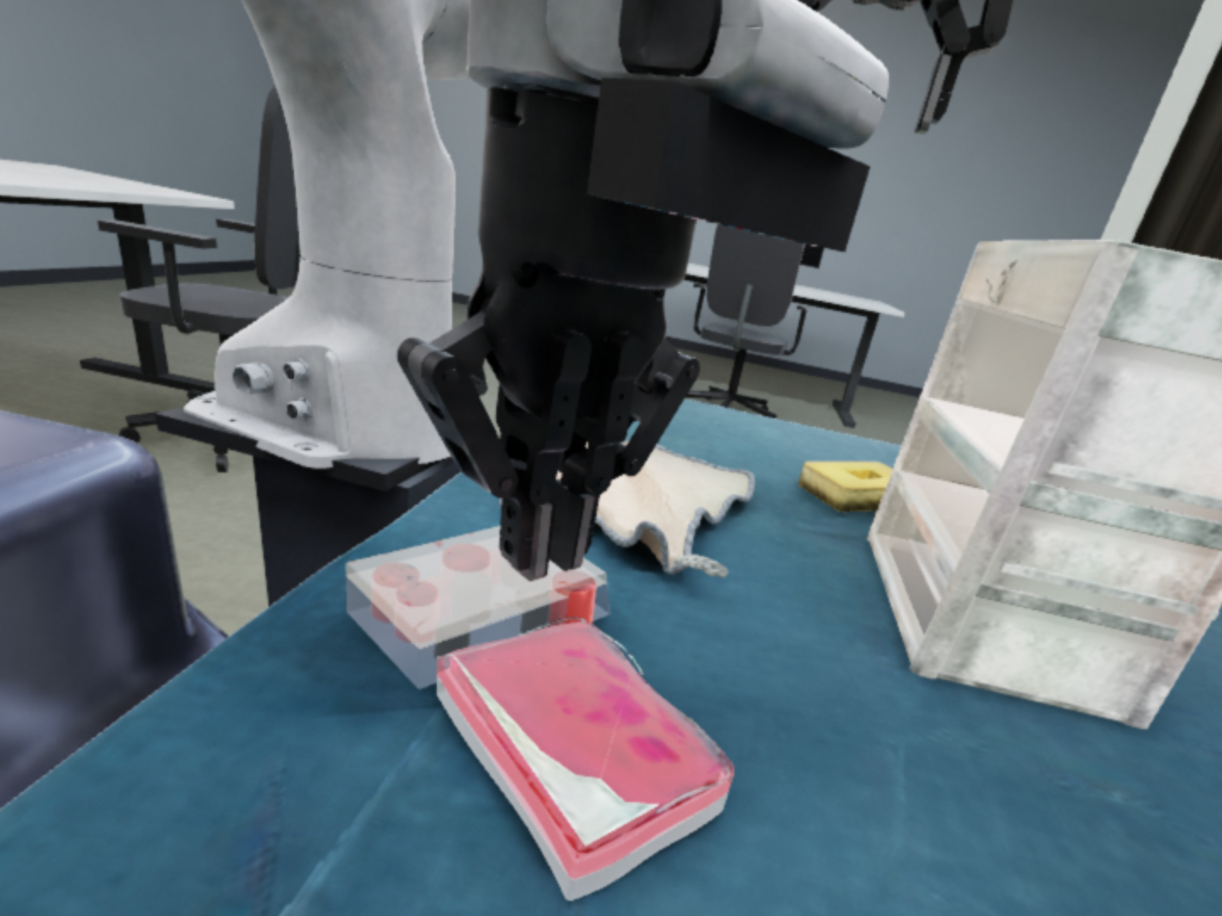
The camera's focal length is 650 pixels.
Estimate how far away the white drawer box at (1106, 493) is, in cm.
33.5
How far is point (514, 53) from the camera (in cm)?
18.0
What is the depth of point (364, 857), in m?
0.232
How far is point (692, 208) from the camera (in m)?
0.162
